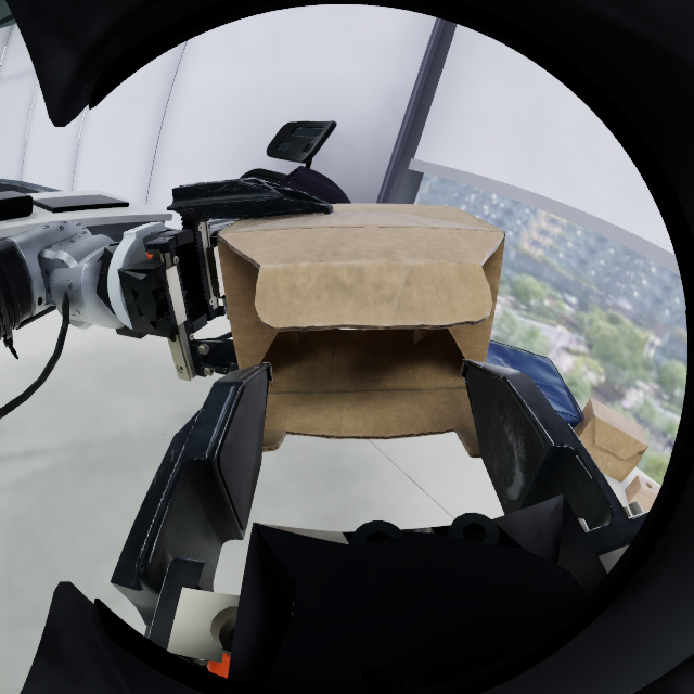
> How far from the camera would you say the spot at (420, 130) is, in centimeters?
It's roughly 95.4 cm from the lens.
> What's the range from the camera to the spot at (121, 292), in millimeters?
The camera is 156 mm from the spot at (121, 292).
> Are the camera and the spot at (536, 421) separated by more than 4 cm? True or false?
True.
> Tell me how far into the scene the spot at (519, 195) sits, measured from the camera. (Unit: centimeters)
I'd estimate 76.3 cm.
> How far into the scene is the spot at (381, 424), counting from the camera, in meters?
The spot at (381, 424) sits about 0.121 m away.
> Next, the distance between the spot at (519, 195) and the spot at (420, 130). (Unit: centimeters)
It's about 40.6 cm.
